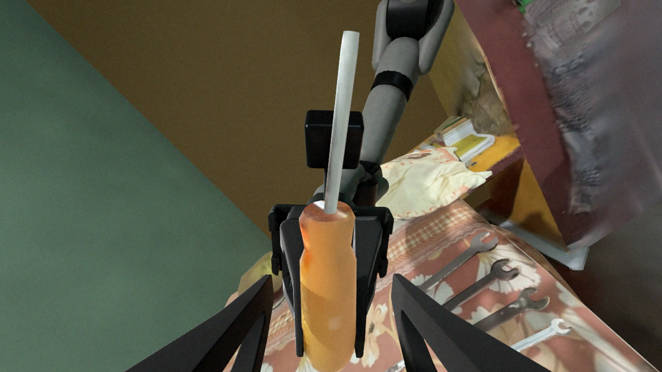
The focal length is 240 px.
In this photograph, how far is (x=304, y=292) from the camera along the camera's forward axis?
0.11 metres

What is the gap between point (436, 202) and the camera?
15.98 inches

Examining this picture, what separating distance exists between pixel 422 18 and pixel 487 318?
387 millimetres

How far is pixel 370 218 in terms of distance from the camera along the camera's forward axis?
0.19 m

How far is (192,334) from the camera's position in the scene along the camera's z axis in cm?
6.3

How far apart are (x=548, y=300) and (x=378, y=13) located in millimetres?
436

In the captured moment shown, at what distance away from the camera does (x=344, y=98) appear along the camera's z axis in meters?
0.08

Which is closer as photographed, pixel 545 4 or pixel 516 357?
pixel 516 357

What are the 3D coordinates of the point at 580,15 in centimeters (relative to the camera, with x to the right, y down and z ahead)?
(67.9, -46.4, 66.2)

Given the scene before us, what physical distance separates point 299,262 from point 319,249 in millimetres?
58

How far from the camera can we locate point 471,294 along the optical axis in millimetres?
261

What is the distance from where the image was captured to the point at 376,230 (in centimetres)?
17.2

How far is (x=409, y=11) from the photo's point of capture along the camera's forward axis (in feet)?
1.15

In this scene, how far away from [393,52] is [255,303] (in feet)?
1.31

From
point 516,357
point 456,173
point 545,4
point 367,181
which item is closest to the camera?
point 516,357

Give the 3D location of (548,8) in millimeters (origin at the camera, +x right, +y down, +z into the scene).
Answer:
(545, -444, 608)

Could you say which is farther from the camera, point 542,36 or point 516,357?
point 542,36
